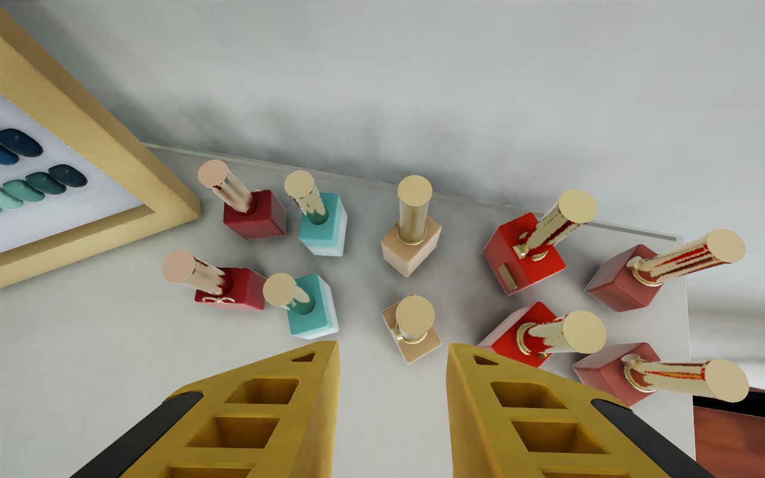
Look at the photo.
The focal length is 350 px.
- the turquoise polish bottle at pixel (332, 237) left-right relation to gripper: Left.
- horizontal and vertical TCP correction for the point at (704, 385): Right by 0.114 meters, down by 0.037 meters.
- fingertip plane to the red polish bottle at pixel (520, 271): 0.097 meters.
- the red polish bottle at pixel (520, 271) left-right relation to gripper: Right.
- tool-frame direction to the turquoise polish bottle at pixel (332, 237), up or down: Down.
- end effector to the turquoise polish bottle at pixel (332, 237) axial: 0.115 meters.
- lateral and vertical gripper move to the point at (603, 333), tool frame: Right by 0.075 meters, down by 0.018 meters.
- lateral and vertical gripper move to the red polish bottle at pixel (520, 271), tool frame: Right by 0.070 meters, down by 0.034 meters.
